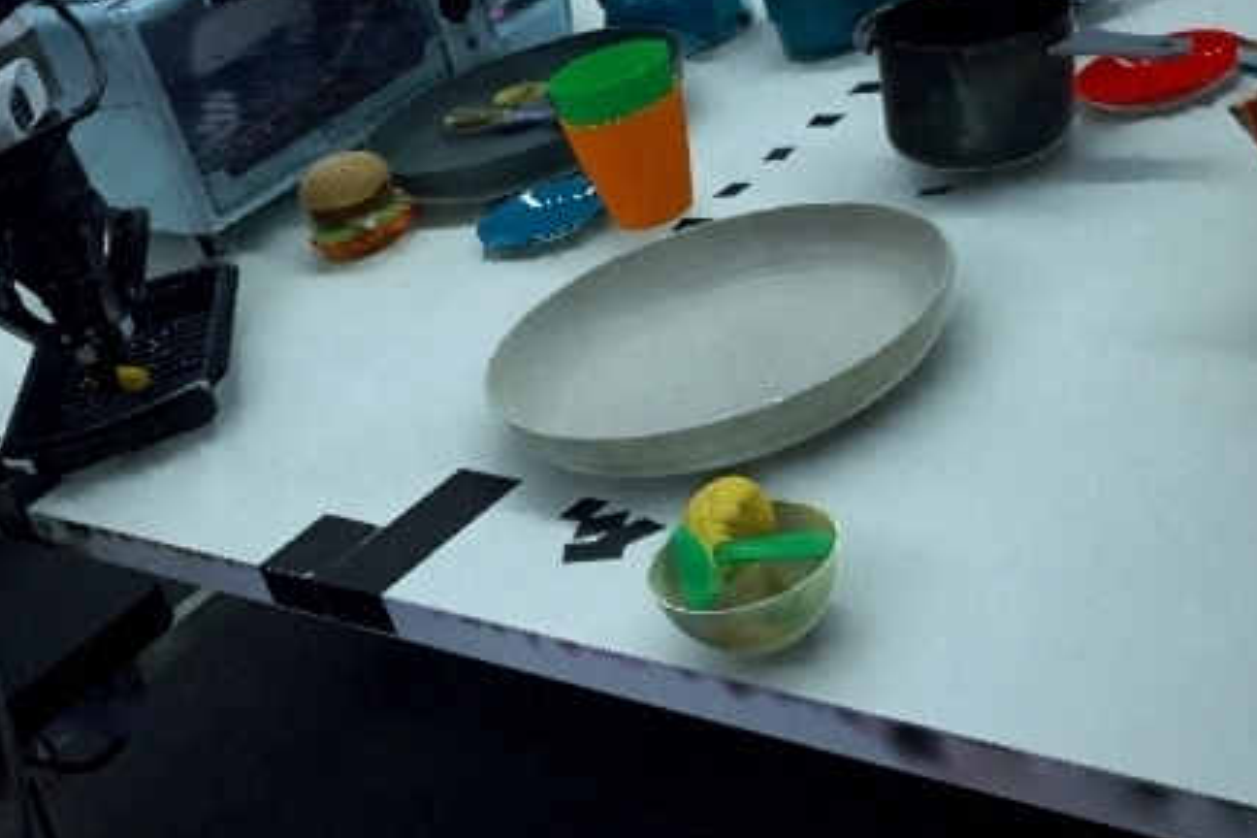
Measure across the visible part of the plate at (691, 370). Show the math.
True size: about 24.8 cm
Edge pixels: (497, 417), (953, 265)
Apparent size = sqrt((953 - 497)^2 + (417 - 265)^2) = 481 px
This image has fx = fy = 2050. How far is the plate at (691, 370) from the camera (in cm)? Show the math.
Distance from the camera = focal length * true size / apparent size = 2050 * 24.8 / 481 = 105.7 cm
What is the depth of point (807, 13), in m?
1.444
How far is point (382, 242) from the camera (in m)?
1.438
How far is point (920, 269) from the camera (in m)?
1.075
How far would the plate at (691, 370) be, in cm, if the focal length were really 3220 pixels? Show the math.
Distance from the camera = focal length * true size / apparent size = 3220 * 24.8 / 481 = 166.0 cm
